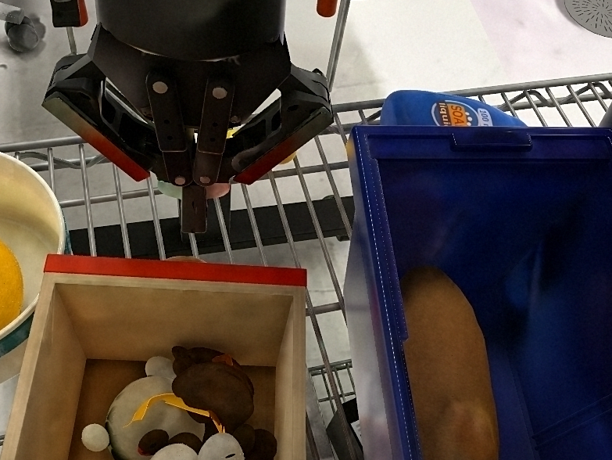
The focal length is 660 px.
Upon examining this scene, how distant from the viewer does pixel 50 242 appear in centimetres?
39.2

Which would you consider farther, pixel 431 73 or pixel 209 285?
pixel 431 73

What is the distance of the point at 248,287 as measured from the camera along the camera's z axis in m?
0.289

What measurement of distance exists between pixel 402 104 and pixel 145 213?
3.019 ft

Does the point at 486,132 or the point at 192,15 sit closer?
the point at 192,15

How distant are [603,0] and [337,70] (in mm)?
837

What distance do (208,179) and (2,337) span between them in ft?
0.392

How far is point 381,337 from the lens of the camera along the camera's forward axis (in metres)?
0.252

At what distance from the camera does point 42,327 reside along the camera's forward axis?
268 millimetres

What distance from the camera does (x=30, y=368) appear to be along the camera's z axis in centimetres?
25.9

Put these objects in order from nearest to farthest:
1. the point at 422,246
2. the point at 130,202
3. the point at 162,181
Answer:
the point at 162,181 → the point at 422,246 → the point at 130,202

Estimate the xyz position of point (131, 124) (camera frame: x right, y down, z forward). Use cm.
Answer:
(-8.5, -5.1, 31.9)

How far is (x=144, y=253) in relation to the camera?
1114 millimetres

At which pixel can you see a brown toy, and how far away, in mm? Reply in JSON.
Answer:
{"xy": [196, 382], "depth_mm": 302}

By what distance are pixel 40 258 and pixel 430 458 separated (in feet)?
0.805

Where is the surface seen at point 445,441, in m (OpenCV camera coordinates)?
(0.062, 0.095, 0.296)

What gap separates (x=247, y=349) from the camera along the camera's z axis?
13.49 inches

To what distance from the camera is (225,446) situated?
0.941 feet
